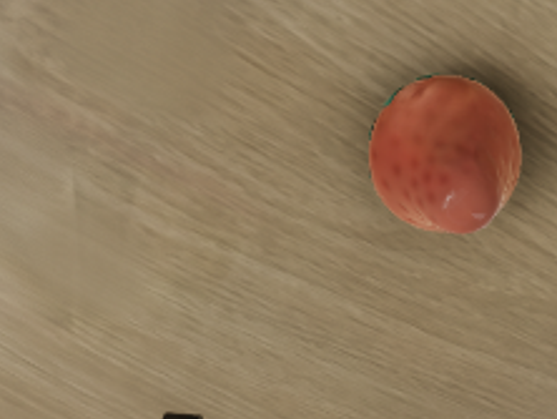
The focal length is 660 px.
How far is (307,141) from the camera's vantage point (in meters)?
0.202

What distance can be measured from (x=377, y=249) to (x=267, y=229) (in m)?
0.037

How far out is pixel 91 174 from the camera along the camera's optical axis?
0.217m

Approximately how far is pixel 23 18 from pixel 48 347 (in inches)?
5.26

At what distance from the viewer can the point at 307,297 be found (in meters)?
0.231

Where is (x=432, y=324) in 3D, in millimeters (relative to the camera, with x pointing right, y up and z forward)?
(55, -42, 232)

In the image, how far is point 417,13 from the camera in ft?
0.586

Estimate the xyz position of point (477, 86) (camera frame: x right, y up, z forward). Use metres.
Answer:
(0.054, 0.033, 0.171)

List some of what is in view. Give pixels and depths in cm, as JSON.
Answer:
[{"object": "red strawberry toy", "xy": [442, 136], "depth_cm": 16.0}]

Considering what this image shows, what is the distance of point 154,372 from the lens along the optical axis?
25.8cm

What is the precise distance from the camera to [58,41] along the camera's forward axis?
195mm

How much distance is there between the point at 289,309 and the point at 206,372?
0.156 ft

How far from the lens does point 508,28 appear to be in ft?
0.581

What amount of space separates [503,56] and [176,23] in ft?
0.317

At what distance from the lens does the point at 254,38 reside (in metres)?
0.188
